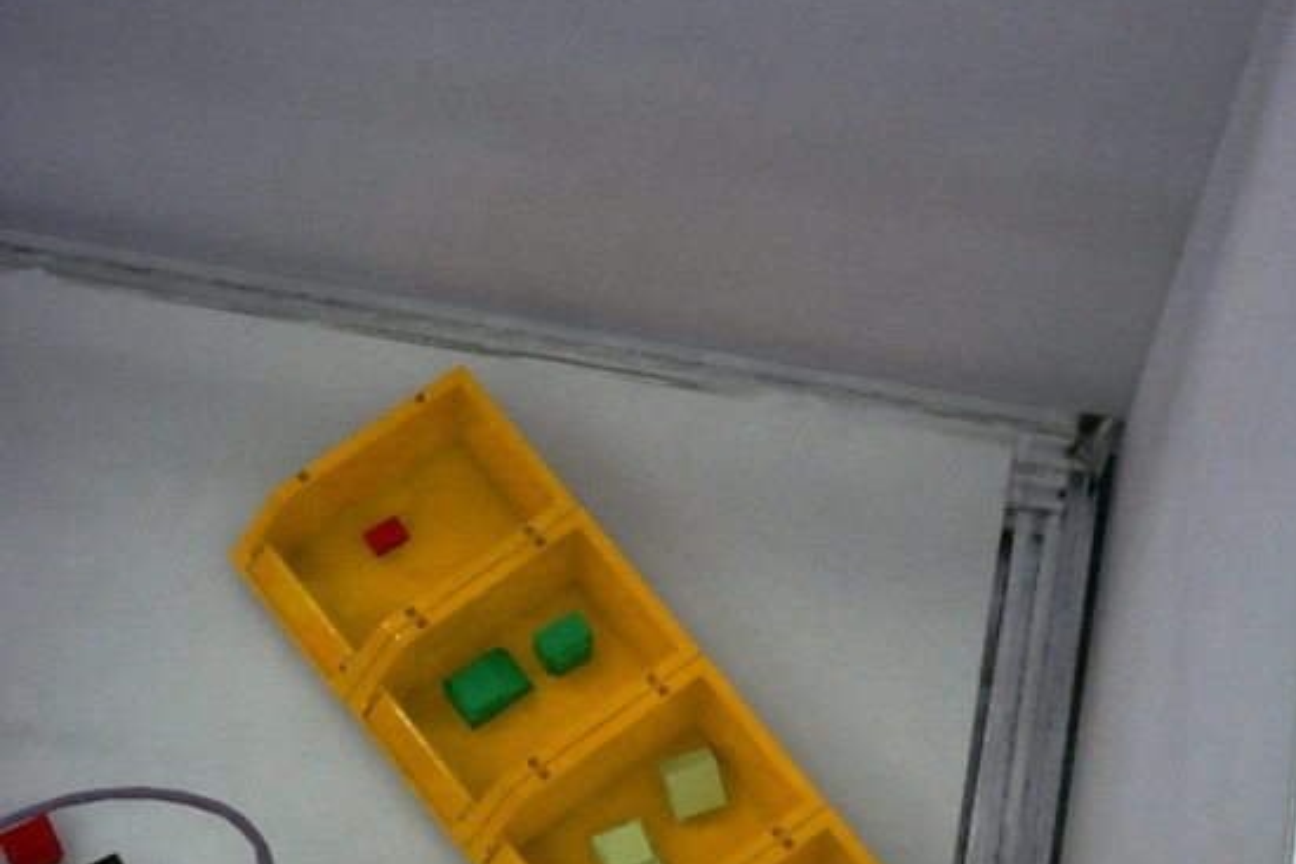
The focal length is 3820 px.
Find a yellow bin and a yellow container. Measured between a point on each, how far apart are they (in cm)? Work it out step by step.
Yellow bin: pixel (564, 825), depth ≈ 233.3 cm
Yellow container: pixel (434, 747), depth ≈ 234.8 cm
Offset in the image plane ≈ 9.3 cm
Depth offset = 234.8 - 233.3 = 1.5 cm
Straight-line distance = sqrt(offset in the image plane^2 + depth offset^2) = sqrt(9.3^2 + 1.5^2) = 9.4 cm
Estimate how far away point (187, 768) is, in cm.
233.8
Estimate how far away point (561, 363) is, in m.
2.479
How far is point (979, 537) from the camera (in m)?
2.424
